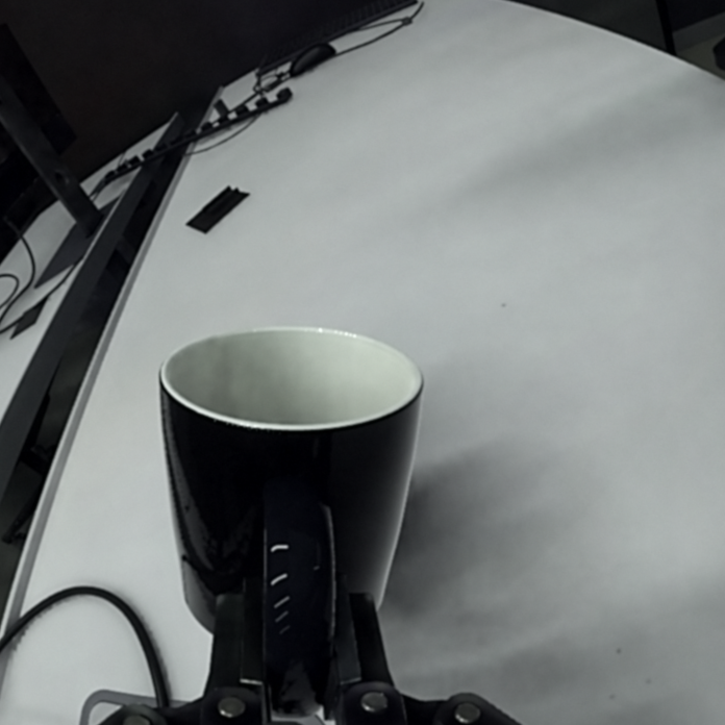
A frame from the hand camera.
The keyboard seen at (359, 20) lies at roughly 96 centimeters from the camera.
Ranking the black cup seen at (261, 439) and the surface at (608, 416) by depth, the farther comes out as the surface at (608, 416).
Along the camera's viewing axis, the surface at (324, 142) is 57 centimeters out.
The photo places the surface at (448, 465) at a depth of 24 centimeters.
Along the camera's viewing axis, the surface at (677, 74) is 34 centimeters out.
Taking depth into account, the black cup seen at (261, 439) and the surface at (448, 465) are 15 centimeters apart.
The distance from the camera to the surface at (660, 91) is 33 centimeters.
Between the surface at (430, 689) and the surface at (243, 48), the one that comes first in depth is the surface at (430, 689).
